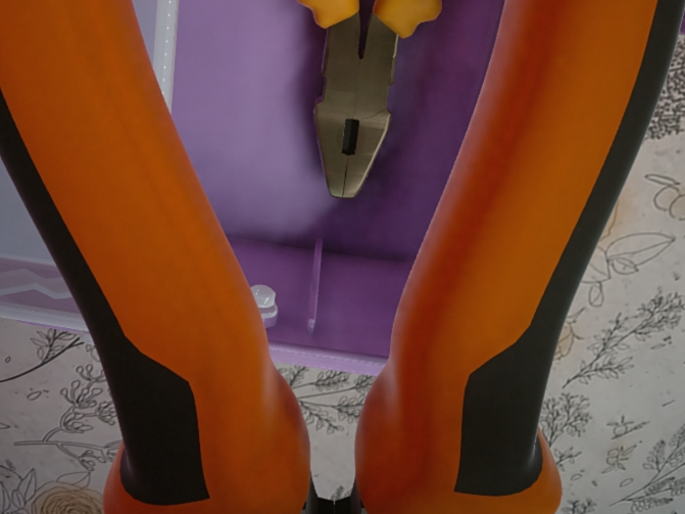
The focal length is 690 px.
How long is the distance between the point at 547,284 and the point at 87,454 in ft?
0.969

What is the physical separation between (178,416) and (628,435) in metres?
0.291

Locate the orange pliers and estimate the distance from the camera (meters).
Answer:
(103,159), 0.053 meters

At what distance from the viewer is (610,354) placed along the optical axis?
290mm

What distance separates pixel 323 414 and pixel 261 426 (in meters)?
0.241

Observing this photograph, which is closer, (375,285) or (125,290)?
(125,290)

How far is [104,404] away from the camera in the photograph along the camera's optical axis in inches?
11.76

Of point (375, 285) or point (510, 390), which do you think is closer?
point (510, 390)

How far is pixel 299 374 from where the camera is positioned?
29.3cm

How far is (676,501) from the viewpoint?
0.324 m

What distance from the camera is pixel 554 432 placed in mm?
307

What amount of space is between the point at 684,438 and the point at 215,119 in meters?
0.245

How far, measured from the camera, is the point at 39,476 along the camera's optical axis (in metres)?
0.314

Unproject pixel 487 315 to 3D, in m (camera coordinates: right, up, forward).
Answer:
(0.013, -0.005, 0.060)

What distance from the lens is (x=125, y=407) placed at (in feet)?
0.206

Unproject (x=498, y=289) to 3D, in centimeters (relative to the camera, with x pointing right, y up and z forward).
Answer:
(1.3, -0.3, 5.9)

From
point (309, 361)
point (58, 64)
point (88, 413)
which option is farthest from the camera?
point (88, 413)

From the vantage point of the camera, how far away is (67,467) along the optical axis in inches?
12.30
